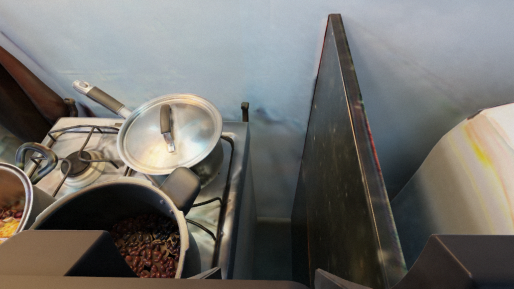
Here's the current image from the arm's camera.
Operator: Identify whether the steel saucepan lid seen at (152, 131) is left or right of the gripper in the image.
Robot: Left
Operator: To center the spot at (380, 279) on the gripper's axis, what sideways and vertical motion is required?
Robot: 4.0 in right / 2.9 in down
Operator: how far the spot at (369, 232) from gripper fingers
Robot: 6.1 in
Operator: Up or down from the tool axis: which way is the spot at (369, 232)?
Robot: Down
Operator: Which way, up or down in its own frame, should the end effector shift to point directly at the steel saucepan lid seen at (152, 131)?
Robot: Down
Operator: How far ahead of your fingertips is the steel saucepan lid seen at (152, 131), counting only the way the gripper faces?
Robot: 11.9 in
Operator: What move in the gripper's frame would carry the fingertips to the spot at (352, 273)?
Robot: 4.1 in right / 5.5 in down / 4.7 in forward
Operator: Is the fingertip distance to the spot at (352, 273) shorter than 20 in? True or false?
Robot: True
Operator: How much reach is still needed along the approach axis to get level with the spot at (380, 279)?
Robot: 2.4 in
